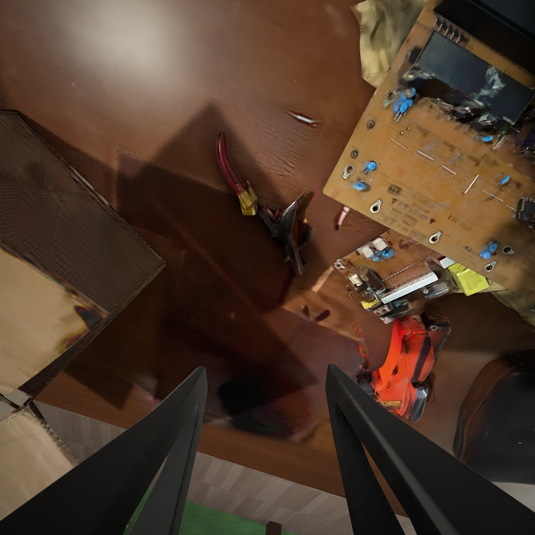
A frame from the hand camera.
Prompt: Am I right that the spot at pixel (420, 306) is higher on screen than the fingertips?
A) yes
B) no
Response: A)

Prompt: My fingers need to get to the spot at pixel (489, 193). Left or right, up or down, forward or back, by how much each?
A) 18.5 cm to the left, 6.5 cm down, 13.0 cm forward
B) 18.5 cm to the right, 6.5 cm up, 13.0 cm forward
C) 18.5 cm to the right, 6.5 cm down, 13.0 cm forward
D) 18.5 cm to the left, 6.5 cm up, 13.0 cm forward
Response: B)

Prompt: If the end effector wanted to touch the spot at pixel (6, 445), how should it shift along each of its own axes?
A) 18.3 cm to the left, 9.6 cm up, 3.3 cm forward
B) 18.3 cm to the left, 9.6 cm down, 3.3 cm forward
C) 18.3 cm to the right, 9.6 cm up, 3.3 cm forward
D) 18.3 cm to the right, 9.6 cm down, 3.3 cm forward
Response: B)

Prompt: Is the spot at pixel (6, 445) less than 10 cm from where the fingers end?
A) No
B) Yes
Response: A)

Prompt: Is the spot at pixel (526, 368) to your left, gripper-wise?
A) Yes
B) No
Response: B)

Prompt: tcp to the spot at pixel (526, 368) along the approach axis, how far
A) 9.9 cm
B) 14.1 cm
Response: B)

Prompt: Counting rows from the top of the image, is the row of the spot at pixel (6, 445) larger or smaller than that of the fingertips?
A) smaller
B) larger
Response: B)

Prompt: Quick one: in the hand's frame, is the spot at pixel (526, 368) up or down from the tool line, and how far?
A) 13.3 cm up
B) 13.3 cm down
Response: B)

